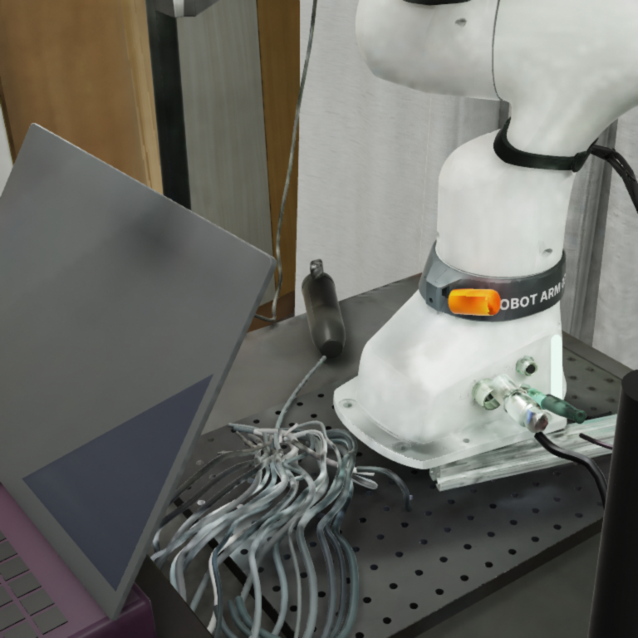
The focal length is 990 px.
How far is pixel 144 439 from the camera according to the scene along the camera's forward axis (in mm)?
611

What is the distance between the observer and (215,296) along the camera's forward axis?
0.596m

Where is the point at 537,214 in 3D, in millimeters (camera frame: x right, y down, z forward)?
(178, -85, 808)

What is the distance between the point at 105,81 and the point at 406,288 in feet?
3.839

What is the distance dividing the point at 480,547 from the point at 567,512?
89mm

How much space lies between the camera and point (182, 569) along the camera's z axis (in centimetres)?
78.1

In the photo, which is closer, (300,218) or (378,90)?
(378,90)

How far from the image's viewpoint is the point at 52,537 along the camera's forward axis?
65.5 cm

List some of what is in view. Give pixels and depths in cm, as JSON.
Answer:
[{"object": "tapered cylinder", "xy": [322, 300], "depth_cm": 113.6}]

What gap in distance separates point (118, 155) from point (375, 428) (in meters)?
1.517

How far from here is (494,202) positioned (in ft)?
2.630

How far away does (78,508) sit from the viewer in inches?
25.29

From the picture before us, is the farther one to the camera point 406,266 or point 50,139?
point 406,266

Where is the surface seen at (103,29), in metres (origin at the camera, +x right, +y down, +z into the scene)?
(-0.455, -0.612, 2.096)

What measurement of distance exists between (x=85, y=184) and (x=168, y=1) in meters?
0.227

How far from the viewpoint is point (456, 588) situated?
770 mm

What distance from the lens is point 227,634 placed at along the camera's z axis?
0.726m

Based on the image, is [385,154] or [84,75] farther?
[84,75]
